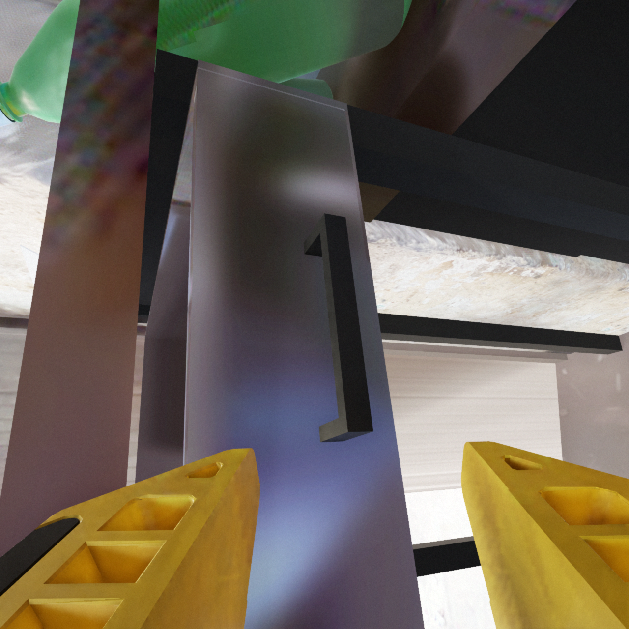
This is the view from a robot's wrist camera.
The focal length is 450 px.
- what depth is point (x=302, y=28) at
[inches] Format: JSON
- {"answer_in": 13.1}
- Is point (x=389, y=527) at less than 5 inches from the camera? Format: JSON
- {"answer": false}
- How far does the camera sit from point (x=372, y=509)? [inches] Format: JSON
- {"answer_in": 6.7}
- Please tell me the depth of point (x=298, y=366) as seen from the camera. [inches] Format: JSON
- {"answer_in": 7.1}
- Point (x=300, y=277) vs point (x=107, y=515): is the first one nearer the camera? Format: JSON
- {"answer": false}
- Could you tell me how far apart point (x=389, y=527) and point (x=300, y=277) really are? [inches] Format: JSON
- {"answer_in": 4.2}
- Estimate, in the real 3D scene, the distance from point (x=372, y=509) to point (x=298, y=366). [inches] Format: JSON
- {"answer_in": 2.4}
